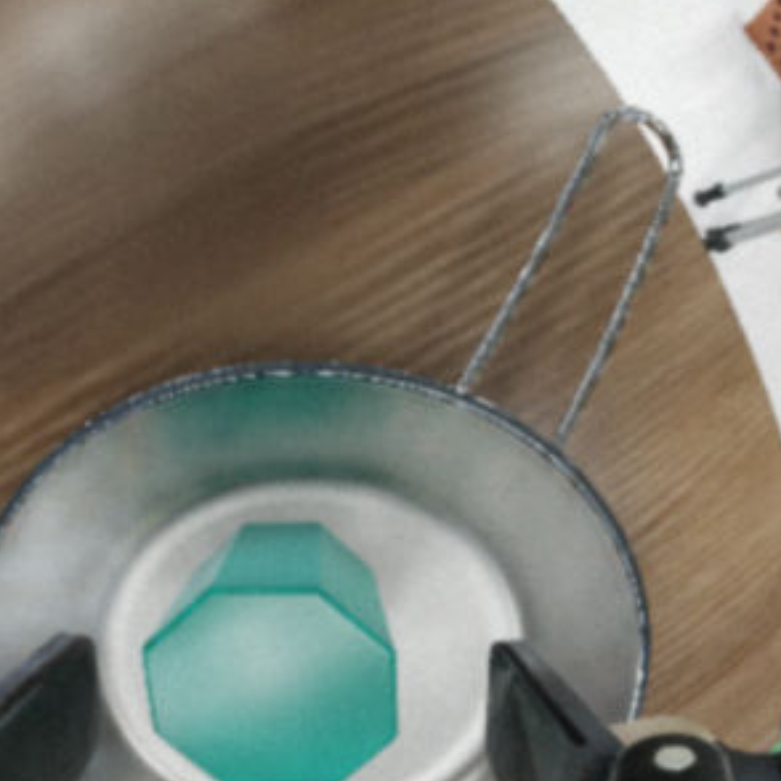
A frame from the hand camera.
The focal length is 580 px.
depth of the spot at (x=240, y=54)
12.6 cm
How far is the spot at (x=27, y=30) from the end effector fingertips?
16.3 cm
Vertical misalignment, gripper frame, to the spot at (x=240, y=54): how much and which way?
up: 12.9 cm
sideways offset the spot at (x=118, y=537) vs gripper
left: 3.6 cm
Would moving the gripper 6 cm in its pointing direction leave it still before the spot at (x=118, y=537)?
no
Am I supposed to move up or down in my camera frame to point at the spot at (x=118, y=537)?
up
For alignment with the spot at (x=240, y=54), would you move the gripper left or right?
left
